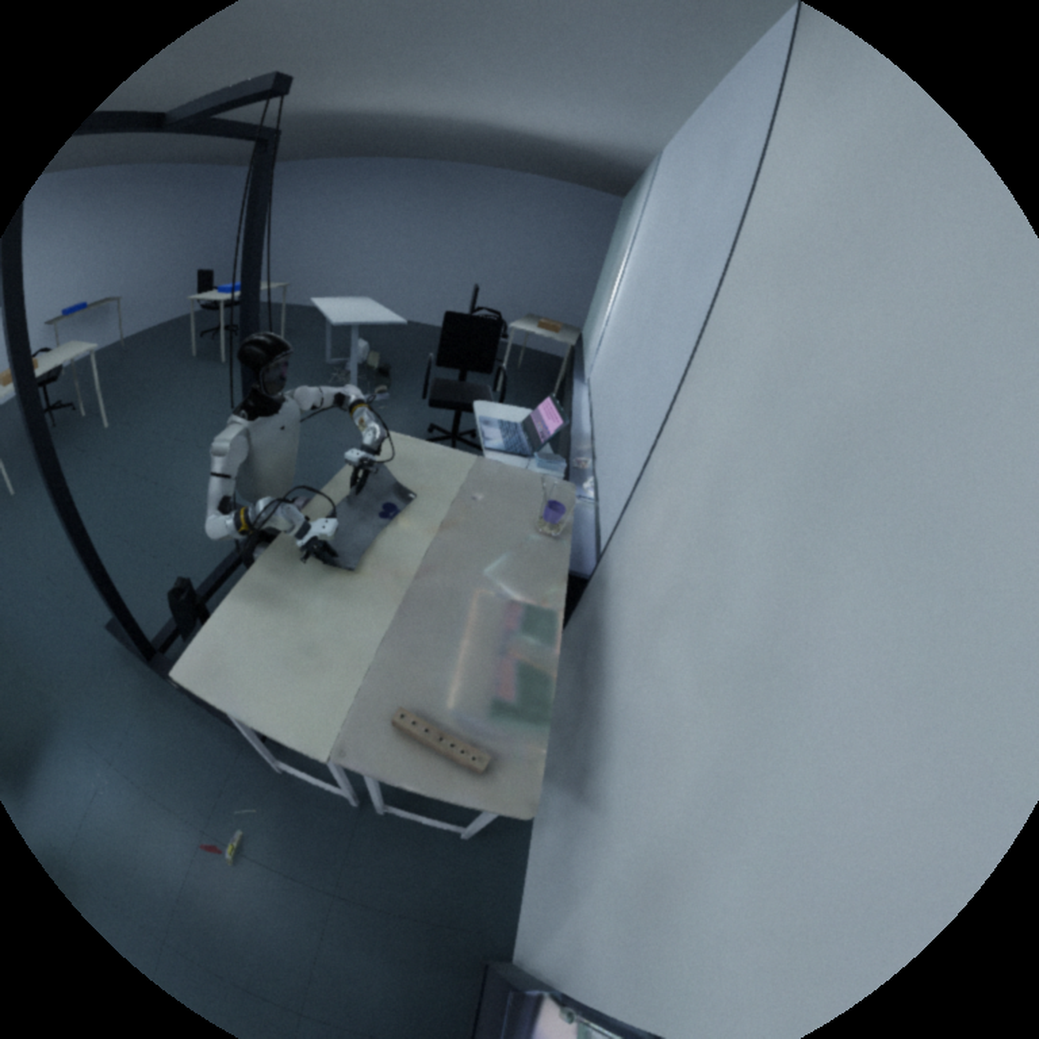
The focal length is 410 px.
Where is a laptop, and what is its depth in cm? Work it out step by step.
Location: (548, 422)
Endpoints: (483, 444), (566, 418)
Apparent span = sqrt((566 - 483)**2 + (444 - 418)**2) = 87 px
Real span ~ 41.7 cm
Distance = focal length * real span / apparent span = 410 * 41.7 / 87 = 196.5 cm
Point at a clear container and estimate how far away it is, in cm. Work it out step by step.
Location: (545, 522)
Endpoints: (540, 530), (564, 487)
Apparent span = sqrt((564 - 540)**2 + (530 - 487)**2) = 49 px
Real span ~ 15.2 cm
Distance = focal length * real span / apparent span = 410 * 15.2 / 49 = 127.2 cm
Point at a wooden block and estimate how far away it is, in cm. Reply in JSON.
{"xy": [421, 735], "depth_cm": 64.9}
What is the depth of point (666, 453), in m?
1.084
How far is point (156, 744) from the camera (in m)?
0.928
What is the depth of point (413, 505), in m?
1.203
